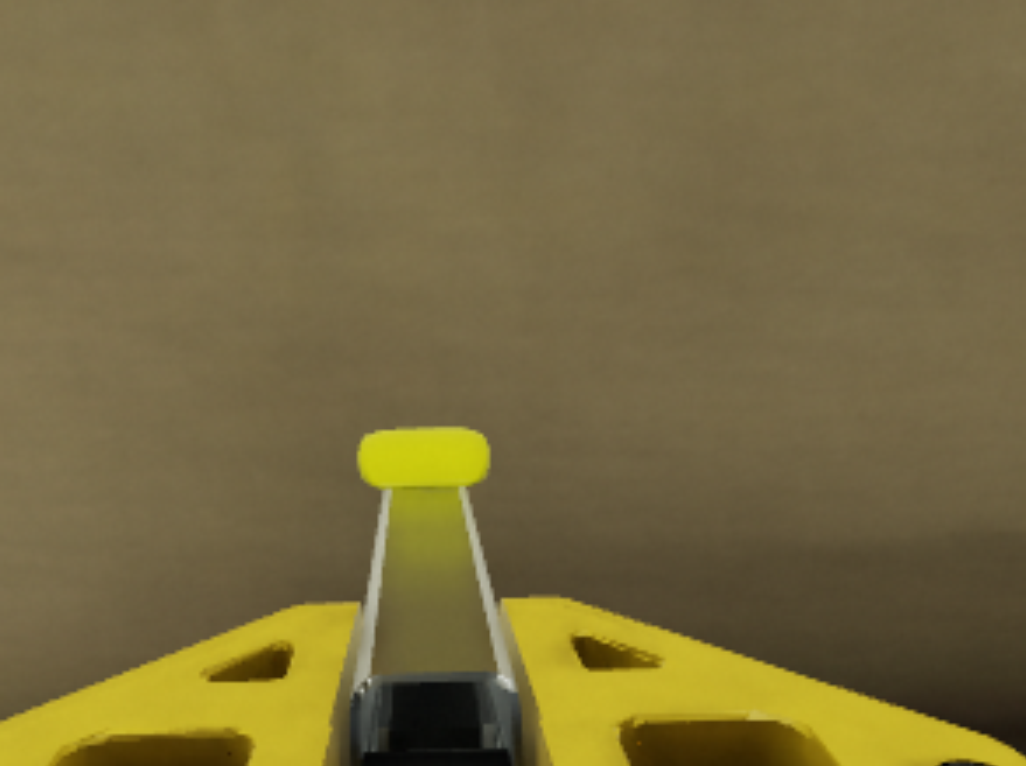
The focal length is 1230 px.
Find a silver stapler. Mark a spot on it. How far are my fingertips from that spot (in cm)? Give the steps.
Where the fingertips would meet: at (430, 656), depth ~ 9.6 cm
Silver stapler: at (428, 666), depth ~ 7.7 cm
Ahead = object depth - fingertip depth = 7.7 - 9.6 = -1.9 cm
Right of the fingertips ~ 0.0 cm
Down from the fingertips ~ -0.4 cm
Distance = sqrt(ahead**2 + right**2 + down**2) = sqrt((-1.9)**2 + 0.0**2 + (-0.4)**2) = 1.9 cm
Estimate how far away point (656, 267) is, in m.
0.24
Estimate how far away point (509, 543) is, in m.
0.29
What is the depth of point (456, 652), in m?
0.08
